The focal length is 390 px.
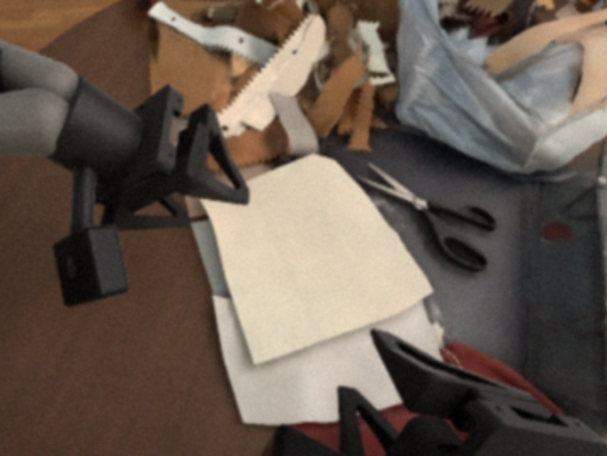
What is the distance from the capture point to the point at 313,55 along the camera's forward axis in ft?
1.609

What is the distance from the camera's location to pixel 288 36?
47.9 centimetres

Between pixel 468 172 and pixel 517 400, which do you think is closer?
pixel 517 400

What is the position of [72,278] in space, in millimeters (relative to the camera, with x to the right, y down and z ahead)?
(-134, 29, 198)

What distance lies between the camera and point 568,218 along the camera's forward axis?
1.619 feet

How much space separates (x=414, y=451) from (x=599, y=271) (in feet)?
1.230

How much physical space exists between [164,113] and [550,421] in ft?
0.799

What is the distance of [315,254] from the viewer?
1.292 feet

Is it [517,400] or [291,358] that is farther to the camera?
[291,358]

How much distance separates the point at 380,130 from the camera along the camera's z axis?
0.508 meters

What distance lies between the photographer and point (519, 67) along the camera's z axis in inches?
17.14

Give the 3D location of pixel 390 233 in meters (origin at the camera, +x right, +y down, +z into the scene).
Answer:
(0.077, 0.007, 0.423)

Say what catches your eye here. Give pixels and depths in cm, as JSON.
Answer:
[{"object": "cream leather strip", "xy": [300, 65], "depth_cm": 48.1}, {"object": "white plastic bag", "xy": [483, 118], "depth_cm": 46.1}, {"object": "brown leather strip", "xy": [342, 75], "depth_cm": 48.2}, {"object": "mixed leather offcuts", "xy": [522, 19], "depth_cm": 41.6}]

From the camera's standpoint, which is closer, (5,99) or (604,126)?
(5,99)

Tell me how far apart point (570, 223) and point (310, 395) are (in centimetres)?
34.1

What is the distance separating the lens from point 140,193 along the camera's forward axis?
0.240 m

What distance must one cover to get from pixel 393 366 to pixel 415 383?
0.083 ft

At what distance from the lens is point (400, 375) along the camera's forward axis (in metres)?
0.206
